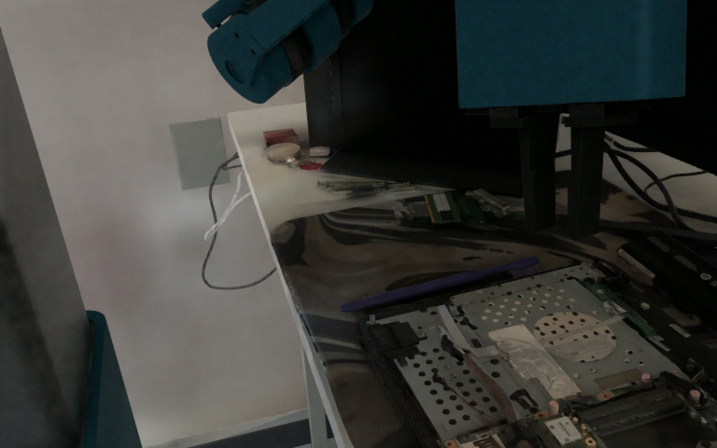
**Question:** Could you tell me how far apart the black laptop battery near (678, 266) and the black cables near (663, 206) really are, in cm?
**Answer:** 12.2 cm

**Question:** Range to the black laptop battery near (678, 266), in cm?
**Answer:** 57.8 cm

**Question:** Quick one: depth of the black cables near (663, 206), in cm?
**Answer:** 68.2 cm

